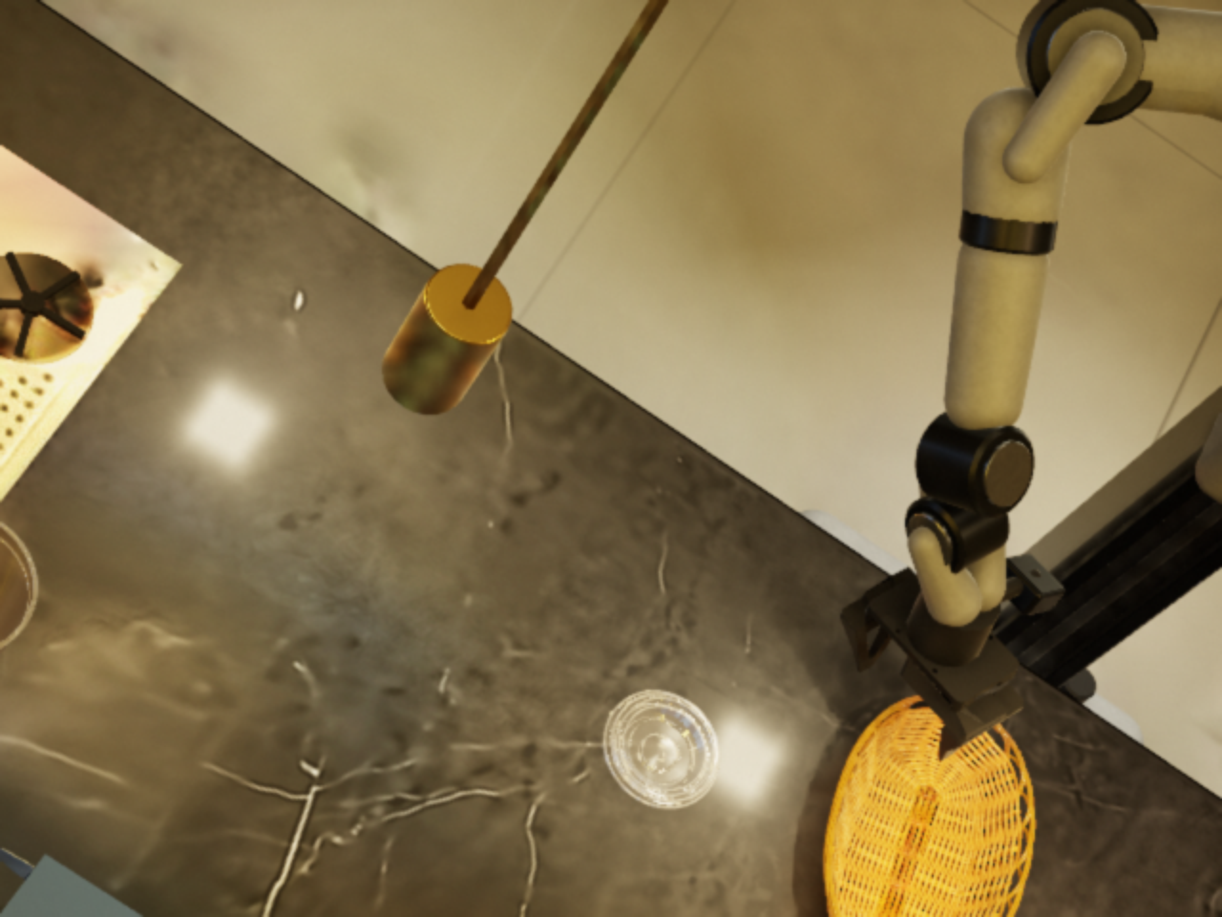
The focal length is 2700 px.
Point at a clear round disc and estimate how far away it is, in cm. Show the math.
Pixel: (674, 728)
Opposite edges: (614, 722), (715, 772)
Apparent size = √((715 − 614)² + (772 − 722)²) = 113 px
Real size ≈ 8.4 cm
Depth = focal length × real size / apparent size = 2700 × 8.4 / 113 = 200.7 cm
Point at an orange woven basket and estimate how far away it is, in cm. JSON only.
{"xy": [850, 810], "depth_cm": 201.2}
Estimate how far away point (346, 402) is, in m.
2.034
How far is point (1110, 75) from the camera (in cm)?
172.3
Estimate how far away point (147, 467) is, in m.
1.953
